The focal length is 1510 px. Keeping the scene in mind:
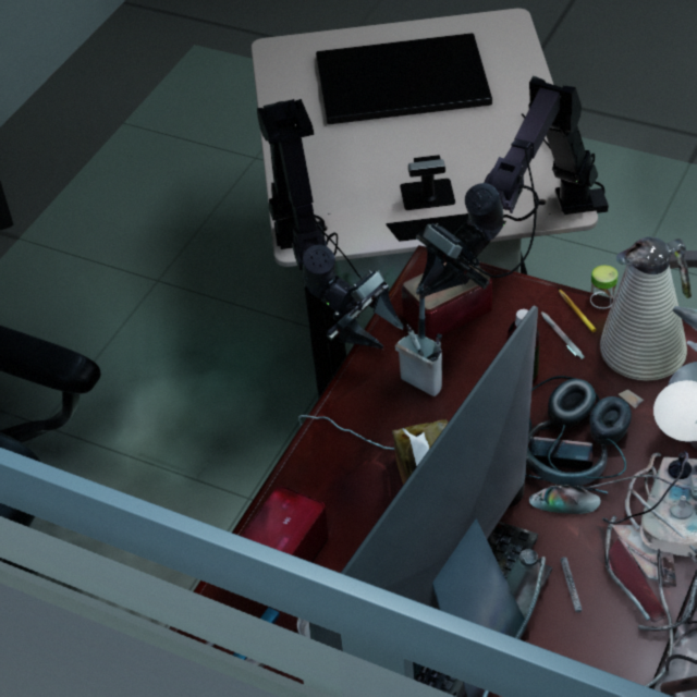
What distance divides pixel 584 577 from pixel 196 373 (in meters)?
1.583

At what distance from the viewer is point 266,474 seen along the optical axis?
11.838 ft

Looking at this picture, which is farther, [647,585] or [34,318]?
[34,318]

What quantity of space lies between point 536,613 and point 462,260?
2.082 feet

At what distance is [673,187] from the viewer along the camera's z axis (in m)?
4.227

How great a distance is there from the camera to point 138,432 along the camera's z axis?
12.223ft

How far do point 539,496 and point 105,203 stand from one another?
2117 mm

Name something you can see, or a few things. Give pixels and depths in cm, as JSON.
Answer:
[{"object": "flat black slab", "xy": [455, 61], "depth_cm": 351.2}, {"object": "white power strip", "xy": [665, 500], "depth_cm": 257.2}, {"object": "white ribbed jug", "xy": [659, 339], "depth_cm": 275.7}, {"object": "leather chair", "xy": [13, 351], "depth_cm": 308.3}]

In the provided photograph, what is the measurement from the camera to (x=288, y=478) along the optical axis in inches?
106.41

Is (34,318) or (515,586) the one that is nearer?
(515,586)

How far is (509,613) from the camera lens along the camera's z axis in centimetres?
237.5

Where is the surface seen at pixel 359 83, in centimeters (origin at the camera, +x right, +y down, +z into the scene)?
(2.6, -61.3, 347.8)

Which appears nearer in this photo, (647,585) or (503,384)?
(503,384)

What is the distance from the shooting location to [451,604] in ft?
7.315

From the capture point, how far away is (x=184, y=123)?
15.012 feet

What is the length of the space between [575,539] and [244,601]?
573 millimetres

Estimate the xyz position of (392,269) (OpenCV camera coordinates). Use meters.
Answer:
(0.098, -0.176, 3.355)

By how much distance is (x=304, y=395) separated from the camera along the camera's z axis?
12.385ft
